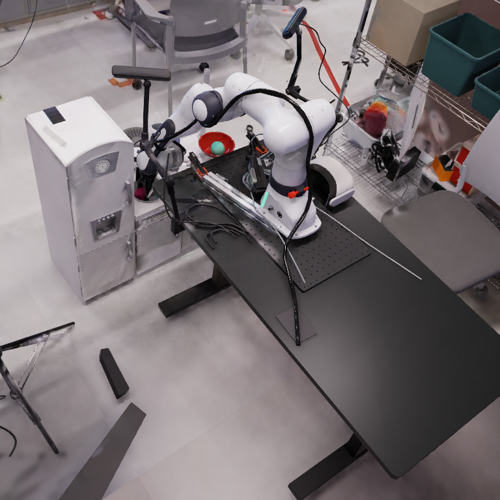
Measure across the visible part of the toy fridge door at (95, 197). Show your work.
Actual size ≈ 23.6 cm
Edges: (71, 200), (133, 193)
Size in the image = √((133 - 71)² + (200 - 193)²) = 62 px
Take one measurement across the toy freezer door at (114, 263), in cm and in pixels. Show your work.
Actual size ≈ 25.4 cm
Edges: (80, 278), (135, 255)
Size in the image = √((135 - 80)² + (278 - 255)²) = 60 px
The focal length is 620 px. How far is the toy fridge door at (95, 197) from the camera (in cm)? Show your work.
Distance from the camera = focal length × actual size / size in the image = 620 × 23.6 / 62 = 236.0 cm
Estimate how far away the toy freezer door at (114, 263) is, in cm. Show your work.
Distance from the camera = focal length × actual size / size in the image = 620 × 25.4 / 60 = 262.5 cm
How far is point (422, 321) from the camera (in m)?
1.899
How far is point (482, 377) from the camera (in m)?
1.800
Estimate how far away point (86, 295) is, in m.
2.587
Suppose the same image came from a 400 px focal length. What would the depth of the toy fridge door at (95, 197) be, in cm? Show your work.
Distance from the camera = focal length × actual size / size in the image = 400 × 23.6 / 62 = 152.3 cm
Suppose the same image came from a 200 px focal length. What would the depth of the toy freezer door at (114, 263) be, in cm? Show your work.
Distance from the camera = focal length × actual size / size in the image = 200 × 25.4 / 60 = 84.7 cm
